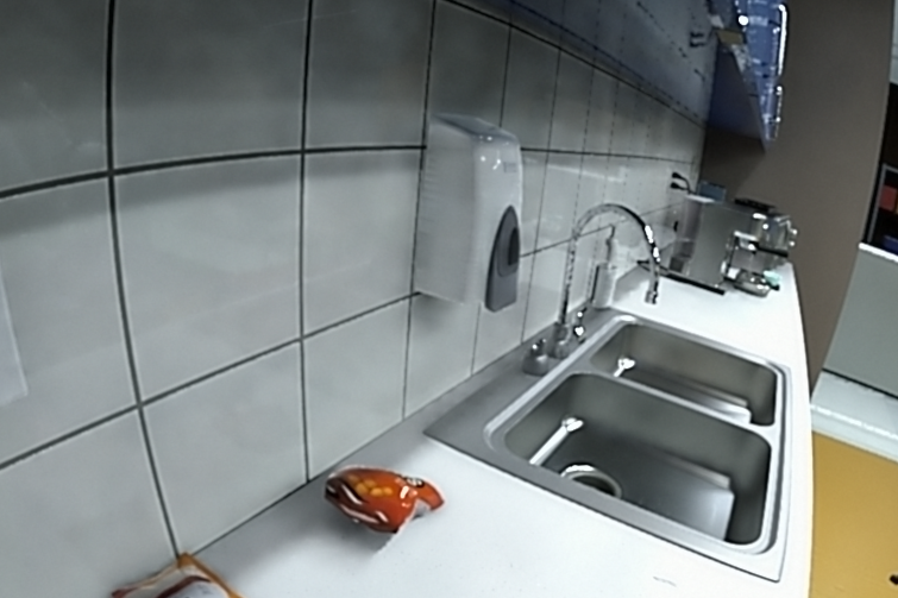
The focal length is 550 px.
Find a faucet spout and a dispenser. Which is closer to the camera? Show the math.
Faucet spout: pixel (591, 213), depth ~ 92.1 cm
Dispenser: pixel (510, 251), depth ~ 70.2 cm
Depths: 70.2 < 92.1
Closer to the camera: dispenser
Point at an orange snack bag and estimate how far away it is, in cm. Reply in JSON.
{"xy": [383, 496], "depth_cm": 59.0}
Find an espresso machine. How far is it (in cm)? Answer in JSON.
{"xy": [722, 228], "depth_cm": 161.1}
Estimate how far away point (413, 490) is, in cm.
61.7
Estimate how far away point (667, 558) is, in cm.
59.1
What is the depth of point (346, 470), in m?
0.626
